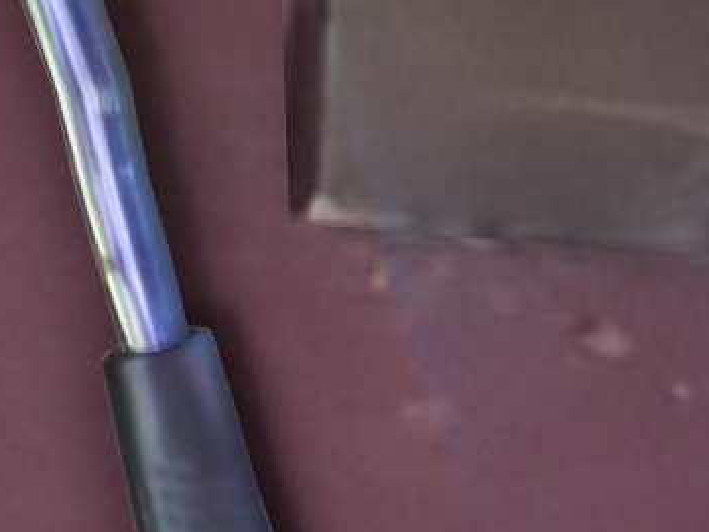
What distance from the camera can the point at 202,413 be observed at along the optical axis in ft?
1.315

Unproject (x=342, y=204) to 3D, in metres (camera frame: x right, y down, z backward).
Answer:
(-0.002, -0.011, -0.405)

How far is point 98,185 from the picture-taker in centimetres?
39.1

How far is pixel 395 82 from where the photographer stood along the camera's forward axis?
0.400 metres

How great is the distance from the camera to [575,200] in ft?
1.322

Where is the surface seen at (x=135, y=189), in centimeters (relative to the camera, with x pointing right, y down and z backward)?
(-3.6, -1.3, -39.2)

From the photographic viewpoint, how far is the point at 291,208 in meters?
0.406

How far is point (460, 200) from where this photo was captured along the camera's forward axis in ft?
1.326

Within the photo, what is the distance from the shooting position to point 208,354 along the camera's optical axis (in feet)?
1.317

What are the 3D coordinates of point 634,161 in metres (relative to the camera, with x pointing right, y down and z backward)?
(0.048, -0.018, -0.401)

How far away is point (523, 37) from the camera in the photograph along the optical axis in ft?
1.301

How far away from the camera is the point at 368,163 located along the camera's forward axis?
0.403 metres
